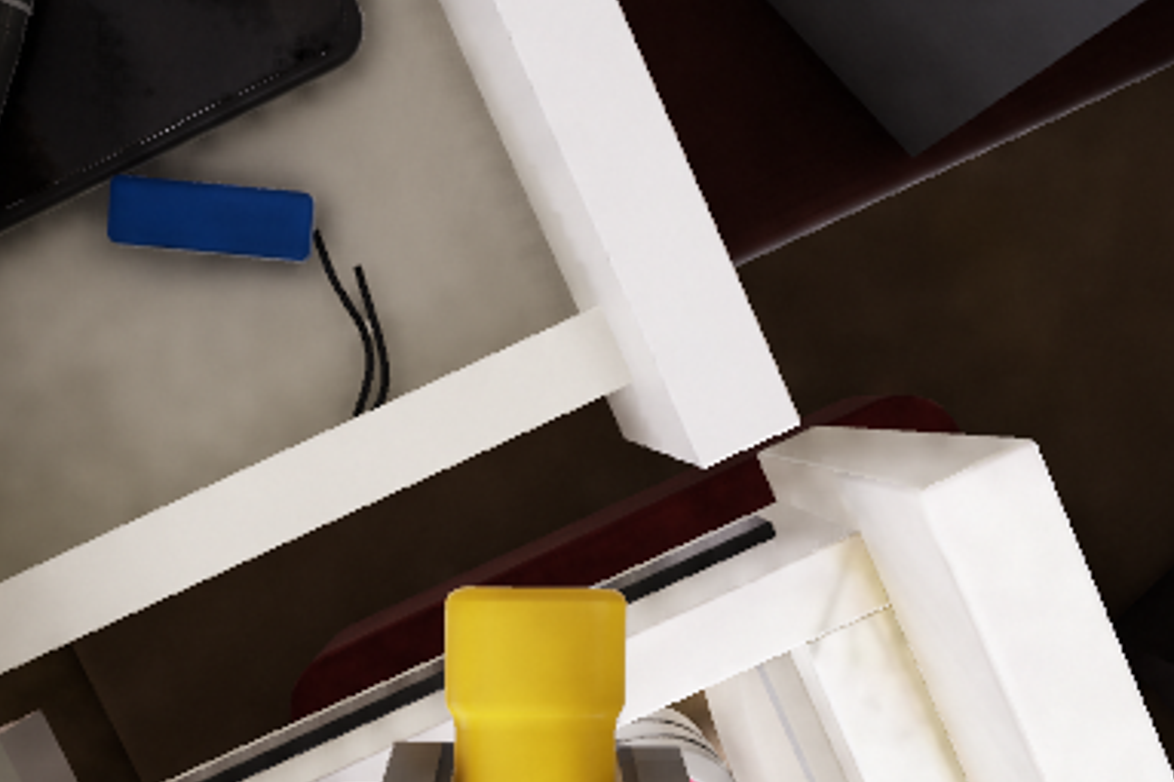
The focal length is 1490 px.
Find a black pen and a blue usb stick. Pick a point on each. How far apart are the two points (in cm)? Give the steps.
Black pen: pixel (1, 50), depth: about 34.4 cm
Blue usb stick: pixel (176, 203), depth: about 35.8 cm
Gap in the image plane: about 4.8 cm
Depth gap = 35.8 - 34.4 = 1.4 cm
Distance = sqrt(gap in the image plane^2 + depth gap^2) = sqrt(4.8^2 + 1.4^2) = 5.0 cm
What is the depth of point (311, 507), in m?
0.290
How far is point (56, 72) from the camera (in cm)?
35.3
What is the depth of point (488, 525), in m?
0.927
